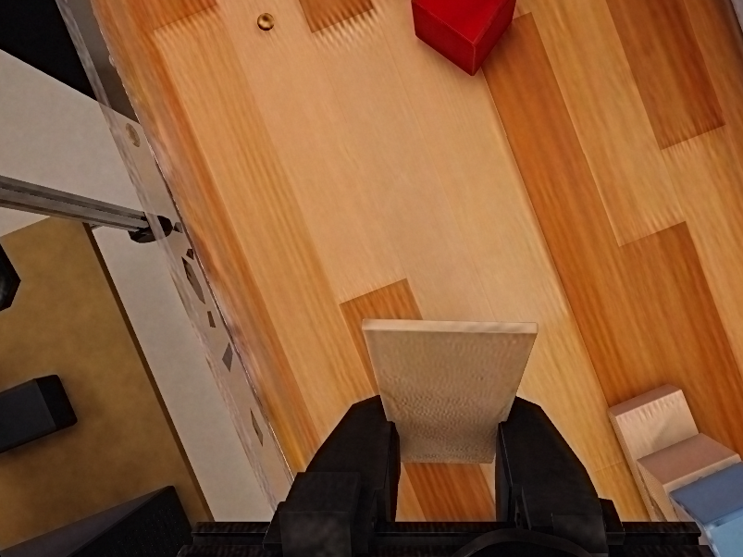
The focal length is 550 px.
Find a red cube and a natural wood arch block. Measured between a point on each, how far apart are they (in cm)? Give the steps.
Red cube: pixel (464, 22), depth ≈ 20.2 cm
Natural wood arch block: pixel (676, 462), depth ≈ 20.8 cm
Gap across the image ≈ 18.1 cm
Depth gap = 20.8 − 20.2 = 0.6 cm
Straight-line distance = √(gap across the image² + depth gap²) = √(18.1² + 0.6²) = 18.1 cm
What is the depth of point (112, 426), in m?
0.611
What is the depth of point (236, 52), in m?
0.231
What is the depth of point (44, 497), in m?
0.615
